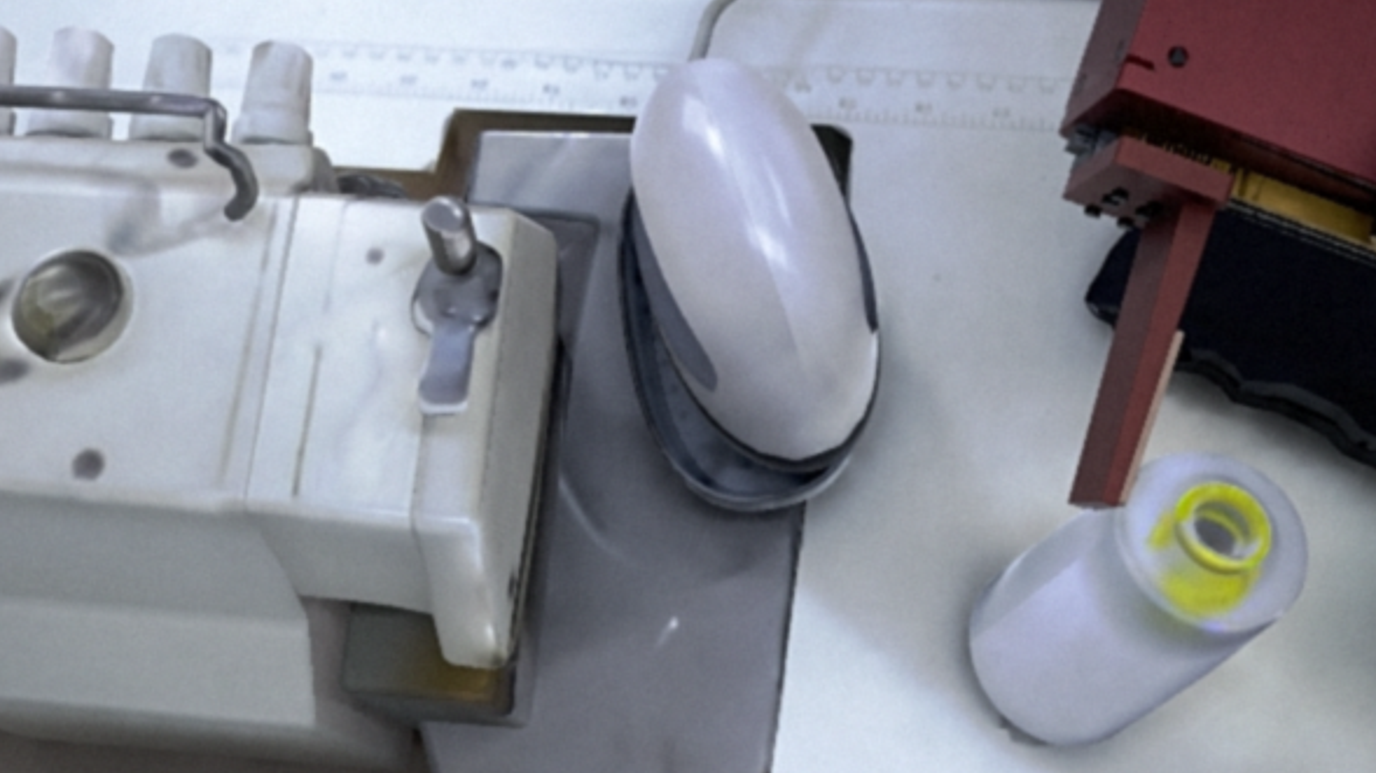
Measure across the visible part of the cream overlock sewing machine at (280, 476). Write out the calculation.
Physical span ≈ 20.7 cm
Edges: (261, 758), (309, 53)
Span in pixels = √((309 - 261)² + (758 - 53)²) = 707 px
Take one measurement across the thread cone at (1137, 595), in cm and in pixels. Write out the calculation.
Physical span ≈ 5.1 cm
Edges: (1077, 515), (1199, 679)
Span in pixels = √((1199 - 1077)² + (679 - 515)²) = 204 px
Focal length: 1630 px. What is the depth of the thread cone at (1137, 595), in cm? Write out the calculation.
Distance = focal length · physical span / span in pixels = 1630 · 5.1 / 204 = 40.8 cm
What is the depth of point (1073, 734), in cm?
45.7
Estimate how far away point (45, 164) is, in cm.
44.2
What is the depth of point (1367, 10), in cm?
33.9
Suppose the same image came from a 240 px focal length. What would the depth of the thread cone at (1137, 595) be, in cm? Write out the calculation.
Distance = focal length · physical span / span in pixels = 240 · 5.1 / 204 = 6.0 cm
